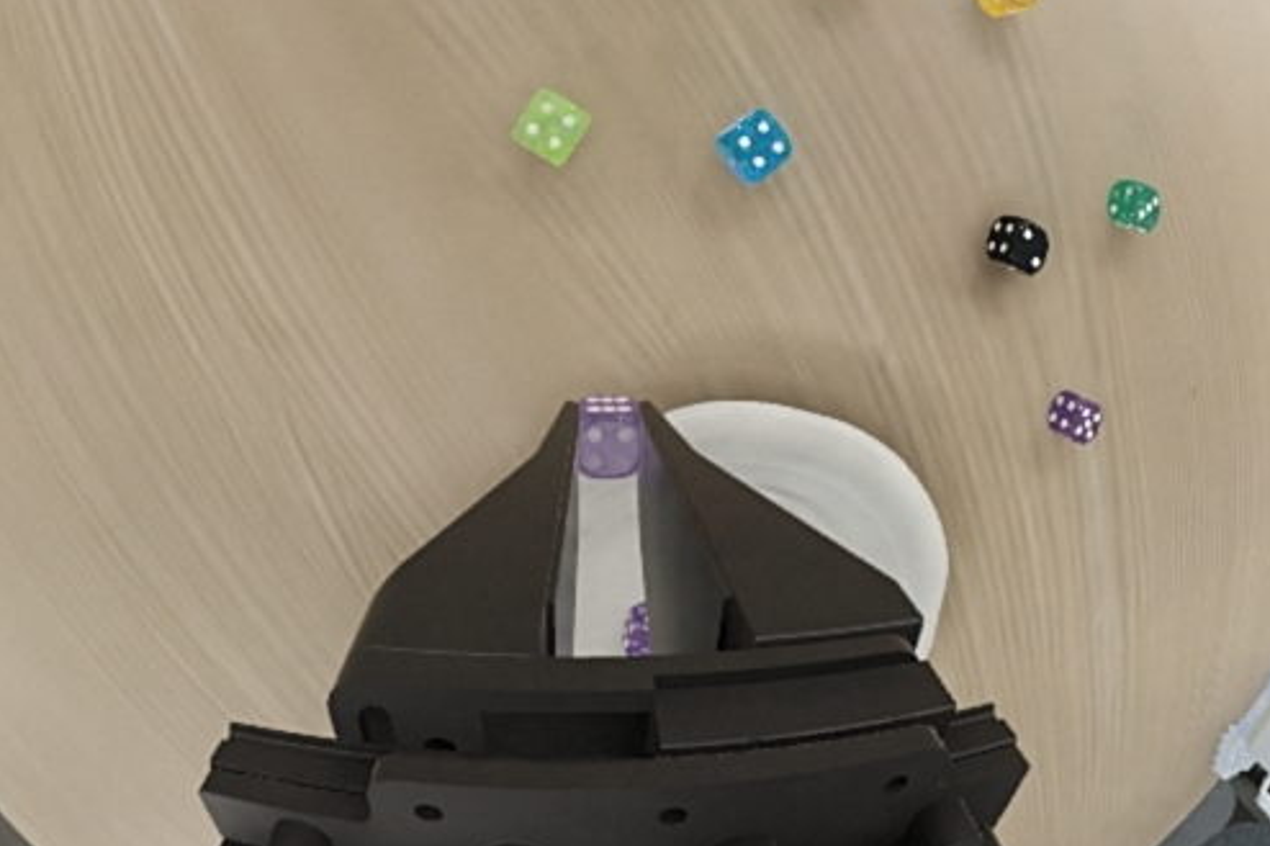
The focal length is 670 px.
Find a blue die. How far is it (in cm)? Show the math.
Pixel: (762, 135)
Edge pixels: (735, 120), (773, 171)
Size in the image = sqrt((773 - 735)^2 + (171 - 120)^2) = 64 px
True size ≈ 1.5 cm
Distance = focal length * true size / size in the image = 670 * 1.5 / 64 = 15.7 cm
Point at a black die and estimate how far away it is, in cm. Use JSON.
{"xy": [1011, 250], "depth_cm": 15.4}
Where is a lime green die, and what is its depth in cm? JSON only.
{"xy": [559, 132], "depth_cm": 14.7}
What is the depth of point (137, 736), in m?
0.209
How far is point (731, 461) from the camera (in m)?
0.168
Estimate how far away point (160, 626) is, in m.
0.194
